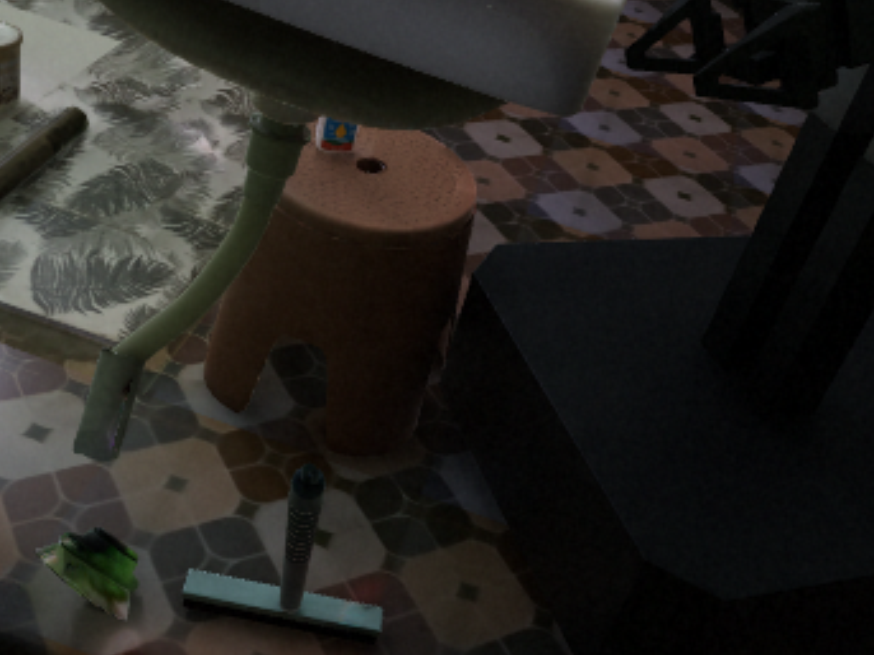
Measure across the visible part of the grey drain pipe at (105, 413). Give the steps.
Actual size ≈ 9.3 cm
Opposite edges: (93, 458), (123, 354)
Size in pixels = sqrt((123 - 93)^2 + (458 - 354)^2) = 108 px
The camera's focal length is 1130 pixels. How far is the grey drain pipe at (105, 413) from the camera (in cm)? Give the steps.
Depth = focal length * actual size / size in pixels = 1130 * 9.3 / 108 = 97.3 cm
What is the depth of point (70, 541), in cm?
114.5
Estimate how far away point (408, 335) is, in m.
1.458
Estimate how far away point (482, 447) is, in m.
1.495
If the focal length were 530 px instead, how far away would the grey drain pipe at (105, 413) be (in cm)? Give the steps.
Depth = focal length * actual size / size in pixels = 530 * 9.3 / 108 = 45.6 cm
